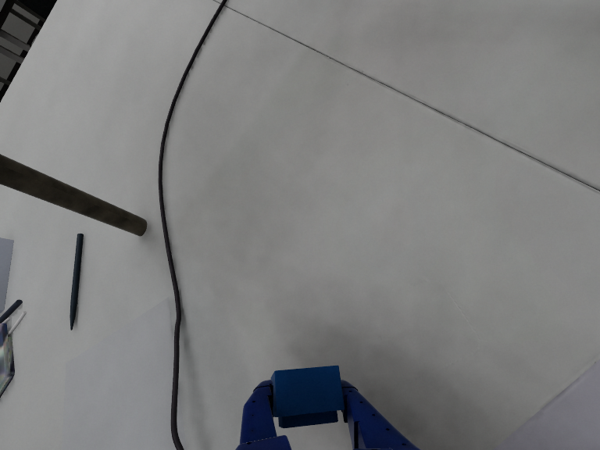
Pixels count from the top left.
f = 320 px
Using depth, how far is the pen @ (x=73, y=313) from the black cable @ (x=173, y=394)?
A. 145 millimetres
B. 257 millimetres
C. 81 millimetres
D. 456 millimetres

B. 257 millimetres

For the black cable @ (x=173, y=394) and the blue block @ (x=292, y=393), how much farther from the camera is the first?
A. 111 millimetres
B. 52 millimetres
C. 163 millimetres
D. 76 millimetres

A. 111 millimetres

Check if the pen @ (x=73, y=313) is closer to camera than the spot at (x=514, y=126).
A. Yes
B. No

B. No

The spot at (x=465, y=266) vs the spot at (x=123, y=368), which is nearer the lens?
A. the spot at (x=465, y=266)
B. the spot at (x=123, y=368)

A. the spot at (x=465, y=266)

Please report the distance between the lens and the spot at (x=294, y=442).
A. 402 millimetres
B. 218 millimetres
C. 741 millimetres
D. 1364 millimetres

B. 218 millimetres

How far away does the spot at (x=258, y=204) sit from the point where this was shot?
A. 297 millimetres
B. 74 millimetres
C. 118 millimetres
D. 187 millimetres

A. 297 millimetres

Any idea how far the spot at (x=258, y=204) is from the blue block @ (x=292, y=393)?
A. 181 millimetres
B. 328 millimetres

A. 181 millimetres

